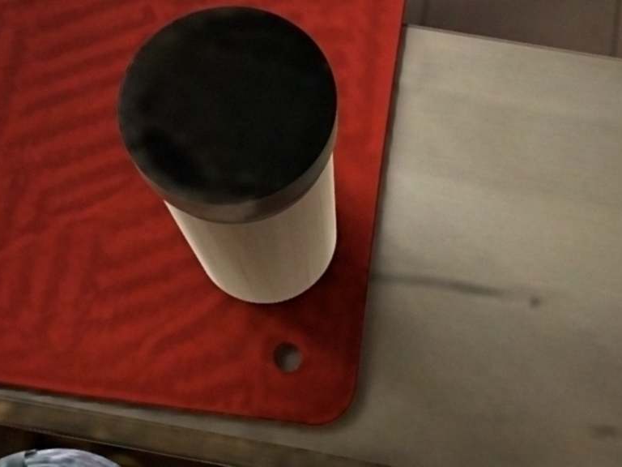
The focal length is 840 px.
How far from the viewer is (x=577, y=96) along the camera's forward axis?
310 mm

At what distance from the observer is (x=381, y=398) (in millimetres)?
279

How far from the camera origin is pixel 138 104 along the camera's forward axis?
19.4cm

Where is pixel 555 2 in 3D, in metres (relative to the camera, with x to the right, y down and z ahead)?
(0.394, -0.372, 1.345)

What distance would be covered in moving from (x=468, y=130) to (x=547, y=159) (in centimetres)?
3.0

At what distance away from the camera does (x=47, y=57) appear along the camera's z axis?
317 mm

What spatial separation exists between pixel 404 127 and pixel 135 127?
13.8 centimetres

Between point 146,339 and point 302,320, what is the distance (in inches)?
2.07

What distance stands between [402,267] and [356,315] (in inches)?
0.95

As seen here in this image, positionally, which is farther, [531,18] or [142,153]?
[531,18]

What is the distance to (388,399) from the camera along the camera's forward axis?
27.9cm

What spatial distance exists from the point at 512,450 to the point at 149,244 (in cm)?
14.0

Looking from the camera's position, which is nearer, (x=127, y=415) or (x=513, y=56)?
(x=127, y=415)

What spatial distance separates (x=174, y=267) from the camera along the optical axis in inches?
11.46

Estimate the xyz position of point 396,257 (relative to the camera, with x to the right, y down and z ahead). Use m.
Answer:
(0.030, 0.008, 0.294)

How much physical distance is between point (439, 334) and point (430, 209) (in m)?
0.04

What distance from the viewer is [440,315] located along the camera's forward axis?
28.7cm

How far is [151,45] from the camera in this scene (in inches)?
7.83

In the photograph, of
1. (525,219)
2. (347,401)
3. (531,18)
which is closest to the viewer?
(347,401)

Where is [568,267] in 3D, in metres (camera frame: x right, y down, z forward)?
(0.090, 0.012, 0.291)

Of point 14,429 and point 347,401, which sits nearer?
point 14,429

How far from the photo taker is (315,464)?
0.22 m

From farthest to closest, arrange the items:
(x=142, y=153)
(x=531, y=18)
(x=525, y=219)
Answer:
(x=531, y=18) > (x=525, y=219) > (x=142, y=153)
